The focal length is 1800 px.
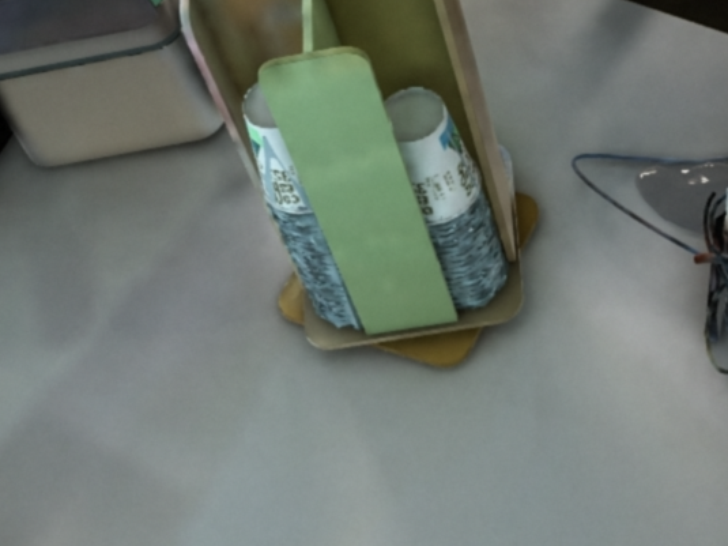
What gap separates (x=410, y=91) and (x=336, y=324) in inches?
11.82

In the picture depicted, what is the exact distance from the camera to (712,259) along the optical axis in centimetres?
174.4

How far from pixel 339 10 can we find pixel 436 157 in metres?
0.16

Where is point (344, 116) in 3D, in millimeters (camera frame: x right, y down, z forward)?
(-16, -133, 1537)

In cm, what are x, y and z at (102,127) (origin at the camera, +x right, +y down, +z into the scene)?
(-29.5, -16.4, 203.2)

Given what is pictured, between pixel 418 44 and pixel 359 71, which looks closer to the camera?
pixel 359 71

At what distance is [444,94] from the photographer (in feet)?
5.51

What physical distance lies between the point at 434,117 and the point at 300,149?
13.1cm

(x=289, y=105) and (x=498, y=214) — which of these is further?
(x=498, y=214)

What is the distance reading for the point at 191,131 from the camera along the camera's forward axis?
204.6cm

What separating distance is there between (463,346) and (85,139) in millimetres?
524

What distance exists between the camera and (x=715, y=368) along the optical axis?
170.4cm

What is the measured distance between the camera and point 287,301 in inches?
74.97

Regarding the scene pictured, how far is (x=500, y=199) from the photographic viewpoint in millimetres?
1762

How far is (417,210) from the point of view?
165.4 cm

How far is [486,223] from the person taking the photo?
174.5 cm

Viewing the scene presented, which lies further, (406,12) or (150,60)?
(150,60)

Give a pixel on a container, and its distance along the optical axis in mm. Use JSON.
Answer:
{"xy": [110, 67], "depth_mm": 1946}
